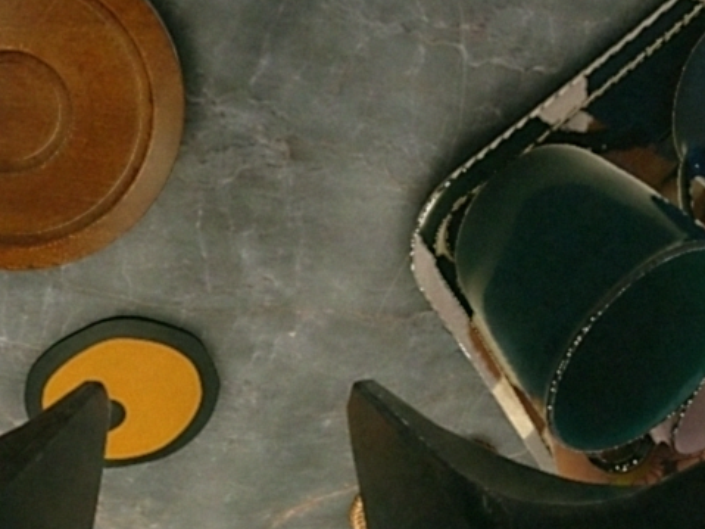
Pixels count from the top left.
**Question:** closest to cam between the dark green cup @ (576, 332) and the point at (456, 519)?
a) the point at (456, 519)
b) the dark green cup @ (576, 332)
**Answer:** a) the point at (456, 519)

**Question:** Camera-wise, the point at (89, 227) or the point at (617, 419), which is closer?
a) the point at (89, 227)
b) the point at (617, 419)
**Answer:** a) the point at (89, 227)

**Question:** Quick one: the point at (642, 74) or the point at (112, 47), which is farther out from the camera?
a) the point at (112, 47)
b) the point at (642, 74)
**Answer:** b) the point at (642, 74)

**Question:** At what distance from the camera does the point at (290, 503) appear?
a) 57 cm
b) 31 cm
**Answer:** b) 31 cm

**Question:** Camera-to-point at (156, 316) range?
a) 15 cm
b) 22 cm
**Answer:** b) 22 cm

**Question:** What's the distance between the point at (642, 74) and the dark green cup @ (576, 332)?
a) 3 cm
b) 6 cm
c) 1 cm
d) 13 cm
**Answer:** d) 13 cm

